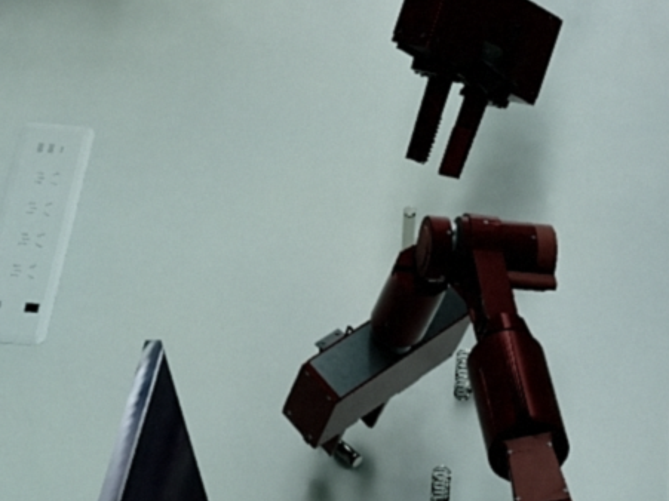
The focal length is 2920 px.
From where this photo was taken, how far away is the point at x=407, y=291?
Options: 1.52 metres | 2.29 metres | 1.01 metres
Answer: 2.29 metres
How far does the flat white rectangular strip at x=30, y=221 lie from the point of view of this shot?
Options: 2.75 metres | 1.37 metres | 0.68 metres
Answer: 2.75 metres
Find the distance between the point at x=70, y=42 and the camera.
Options: 5.52 metres | 1.56 metres | 2.94 metres
Answer: 2.94 metres
